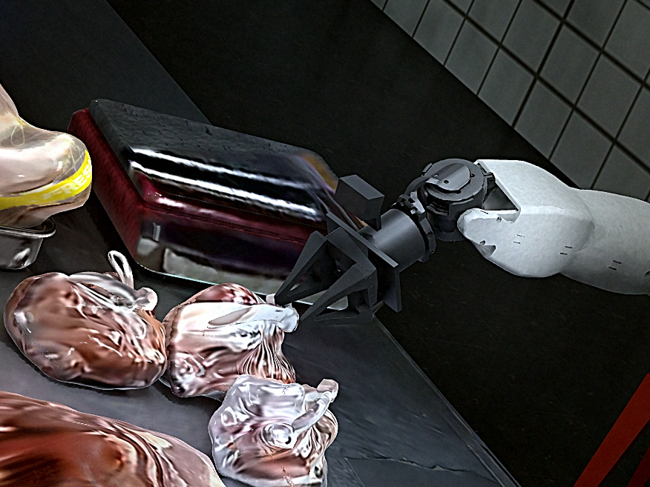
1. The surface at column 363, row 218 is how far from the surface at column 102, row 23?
111 centimetres
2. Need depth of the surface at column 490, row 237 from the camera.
198 centimetres
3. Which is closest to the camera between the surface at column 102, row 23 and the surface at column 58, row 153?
the surface at column 58, row 153
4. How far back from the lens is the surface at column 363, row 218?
187 centimetres
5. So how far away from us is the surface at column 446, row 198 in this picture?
195 centimetres
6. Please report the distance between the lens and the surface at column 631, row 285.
214 centimetres
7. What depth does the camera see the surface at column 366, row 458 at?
193 centimetres
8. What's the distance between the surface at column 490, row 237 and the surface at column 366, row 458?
26 centimetres
